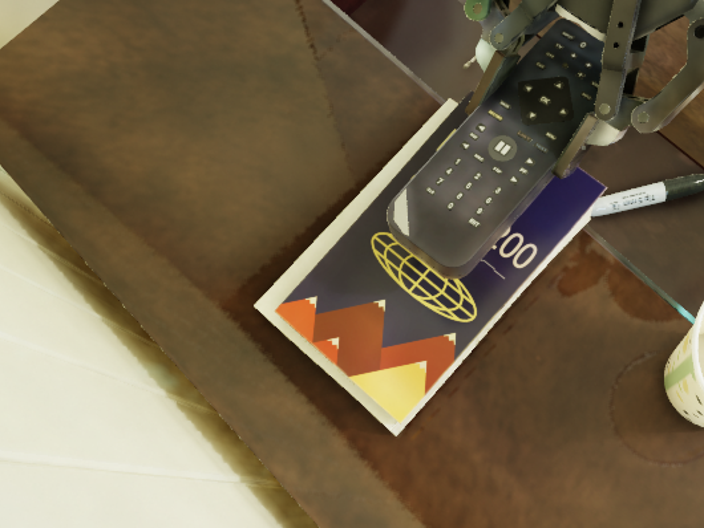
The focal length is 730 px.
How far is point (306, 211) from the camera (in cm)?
52.4
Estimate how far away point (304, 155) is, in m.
0.535
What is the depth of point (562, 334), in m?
0.483
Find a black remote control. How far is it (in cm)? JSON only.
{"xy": [517, 166], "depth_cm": 39.2}
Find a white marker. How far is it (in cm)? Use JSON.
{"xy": [623, 202], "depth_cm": 75.2}
